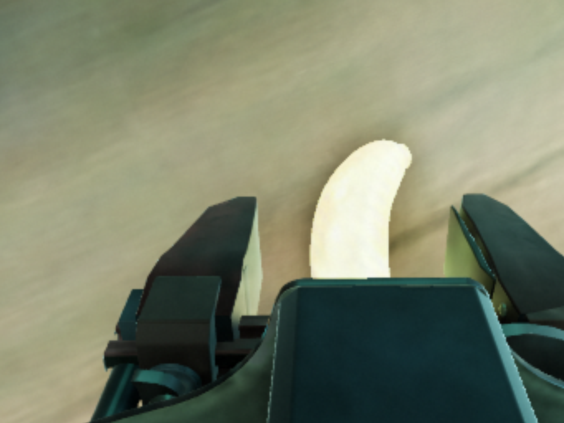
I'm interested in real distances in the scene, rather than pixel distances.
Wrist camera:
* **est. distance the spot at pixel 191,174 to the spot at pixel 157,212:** 0.6 inches
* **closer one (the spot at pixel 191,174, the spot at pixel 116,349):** the spot at pixel 116,349
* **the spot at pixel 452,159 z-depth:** 7.2 inches
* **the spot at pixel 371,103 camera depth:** 7.2 inches
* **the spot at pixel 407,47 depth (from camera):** 7.1 inches
